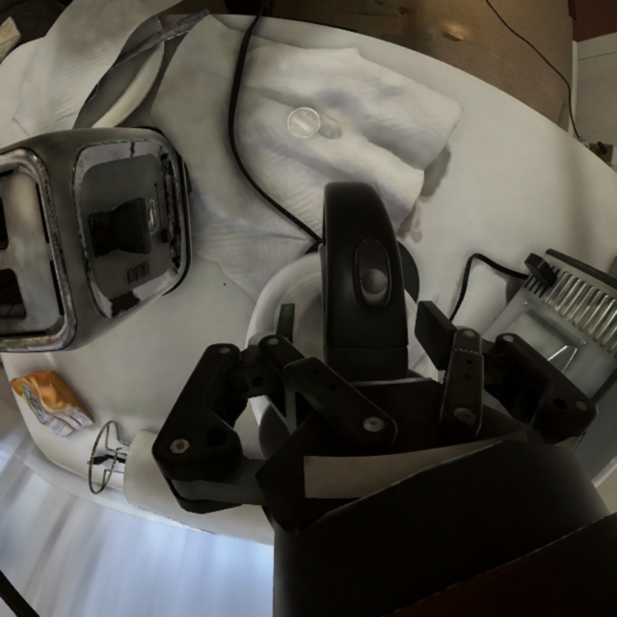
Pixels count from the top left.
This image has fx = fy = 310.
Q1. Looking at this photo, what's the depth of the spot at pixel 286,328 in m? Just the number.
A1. 0.134

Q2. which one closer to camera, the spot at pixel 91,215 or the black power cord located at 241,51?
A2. spot at pixel 91,215

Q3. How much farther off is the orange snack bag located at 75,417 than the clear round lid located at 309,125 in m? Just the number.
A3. 0.132

